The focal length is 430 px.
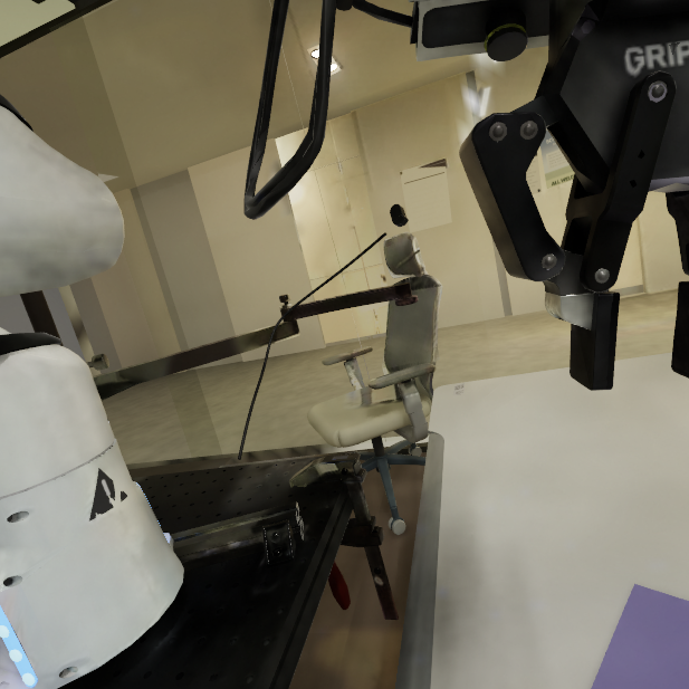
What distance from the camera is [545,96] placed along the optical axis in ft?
0.479

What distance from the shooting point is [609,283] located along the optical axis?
0.151m

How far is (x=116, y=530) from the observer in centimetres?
33.8

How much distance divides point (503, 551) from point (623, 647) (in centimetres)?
15.6

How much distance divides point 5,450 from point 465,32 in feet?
1.247

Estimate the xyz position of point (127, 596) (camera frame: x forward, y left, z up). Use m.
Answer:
(0.332, 0.168, -0.197)

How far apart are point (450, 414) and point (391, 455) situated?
3.680 ft

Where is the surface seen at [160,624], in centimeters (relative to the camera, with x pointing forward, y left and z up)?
(38.2, 16.5, -25.1)

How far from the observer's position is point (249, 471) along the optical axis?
651 mm

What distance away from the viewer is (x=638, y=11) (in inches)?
5.19

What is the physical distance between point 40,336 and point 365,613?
1.396 m

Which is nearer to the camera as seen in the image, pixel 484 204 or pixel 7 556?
pixel 484 204

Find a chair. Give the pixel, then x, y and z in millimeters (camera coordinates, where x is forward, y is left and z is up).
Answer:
(411, 326), at (2041, -321, 84)

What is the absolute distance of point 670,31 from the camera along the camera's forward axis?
13.5 cm

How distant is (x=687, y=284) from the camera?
0.167 m

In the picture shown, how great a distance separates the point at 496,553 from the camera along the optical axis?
20.42 inches

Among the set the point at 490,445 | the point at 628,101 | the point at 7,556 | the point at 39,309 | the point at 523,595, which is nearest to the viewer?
the point at 628,101

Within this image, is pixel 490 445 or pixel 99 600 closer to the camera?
pixel 99 600
